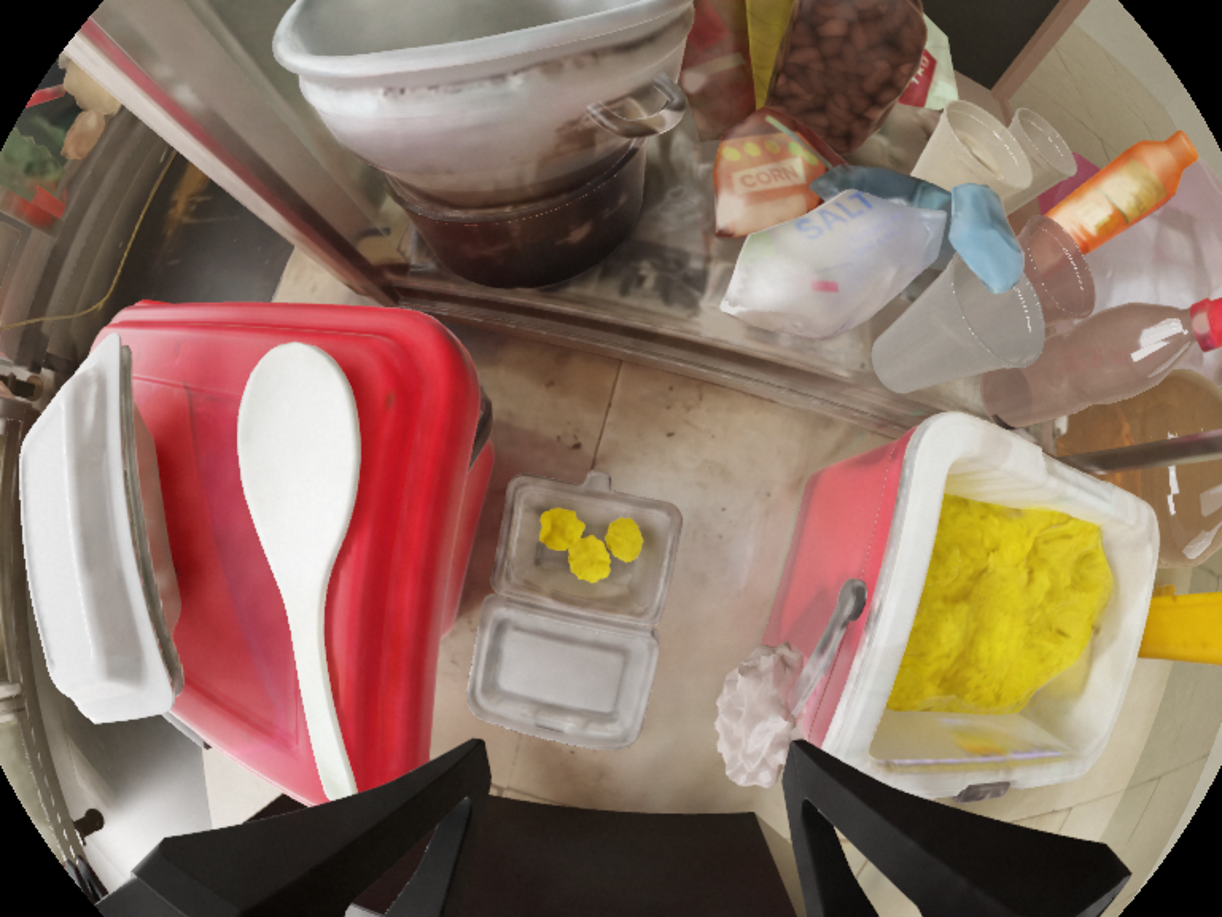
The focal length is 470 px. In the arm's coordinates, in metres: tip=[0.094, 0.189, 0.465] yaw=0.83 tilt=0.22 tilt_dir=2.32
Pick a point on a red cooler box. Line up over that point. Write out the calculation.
Red cooler box: pixel (852, 508)
Where the gripper would land: (631, 565)
Offset right in the picture: about 0.162 m
Offset up in the picture: about 0.055 m
Picture right, in the arm's axes = (cos(yaw), sin(yaw)) = (cos(0.83), sin(0.83)) = (0.675, 0.738)
Picture up, in the arm's axes = (-sin(yaw), cos(yaw)) = (-0.738, 0.675)
Move = offset right * picture right + offset up * picture up = 0.162 * (0.675, 0.738) + 0.055 * (-0.738, 0.675) = (0.069, 0.157) m
New position = tip + move = (0.094, 0.189) + (0.069, 0.157) = (0.163, 0.346) m
Length of the move = sqrt(0.069^2 + 0.157^2) = 0.171 m
Lined up before the move (within 0.02 m)? 0.171 >= 0.02, so no
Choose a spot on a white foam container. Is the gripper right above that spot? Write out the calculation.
White foam container: pixel (115, 548)
Where the gripper would land: (631, 565)
Offset right in the picture: about -0.213 m
Offset up in the picture: about 0.034 m
Picture right, in the arm's axes = (cos(yaw), sin(yaw)) = (cos(0.83), sin(0.83)) = (0.675, 0.738)
Picture up, in the arm's axes = (-sin(yaw), cos(yaw)) = (-0.738, 0.675)
Move = offset right * picture right + offset up * picture up = -0.213 * (0.675, 0.738) + 0.034 * (-0.738, 0.675) = (-0.169, -0.134) m
New position = tip + move = (0.094, 0.189) + (-0.169, -0.134) = (-0.075, 0.055) m
Length of the move = sqrt((-0.169)^2 + (-0.134)^2) = 0.216 m
Lined up (within 0.02 m)? 0.216 >= 0.02, so no
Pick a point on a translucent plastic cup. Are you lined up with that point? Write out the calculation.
Translucent plastic cup: pixel (909, 352)
Where the gripper would land: (631, 565)
Offset right in the picture: about 0.217 m
Offset up in the picture: about 0.173 m
Picture right, in the arm's axes = (cos(yaw), sin(yaw)) = (cos(0.83), sin(0.83)) = (0.675, 0.738)
Picture up, in the arm's axes = (-sin(yaw), cos(yaw)) = (-0.738, 0.675)
Move = offset right * picture right + offset up * picture up = 0.217 * (0.675, 0.738) + 0.173 * (-0.738, 0.675) = (0.019, 0.277) m
New position = tip + move = (0.094, 0.189) + (0.019, 0.277) = (0.113, 0.466) m
Length of the move = sqrt(0.019^2 + 0.277^2) = 0.278 m
Lined up (within 0.02 m)? 0.278 >= 0.02, so no
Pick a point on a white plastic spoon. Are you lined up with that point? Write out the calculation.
White plastic spoon: pixel (296, 425)
Where the gripper would land: (631, 565)
Offset right in the picture: about -0.131 m
Offset up in the picture: about 0.089 m
Picture right, in the arm's axes = (cos(yaw), sin(yaw)) = (cos(0.83), sin(0.83)) = (0.675, 0.738)
Picture up, in the arm's axes = (-sin(yaw), cos(yaw)) = (-0.738, 0.675)
Move = offset right * picture right + offset up * picture up = -0.131 * (0.675, 0.738) + 0.089 * (-0.738, 0.675) = (-0.154, -0.037) m
New position = tip + move = (0.094, 0.189) + (-0.154, -0.037) = (-0.060, 0.152) m
Length of the move = sqrt((-0.154)^2 + (-0.037)^2) = 0.158 m
Lined up (within 0.02 m)? 0.158 >= 0.02, so no
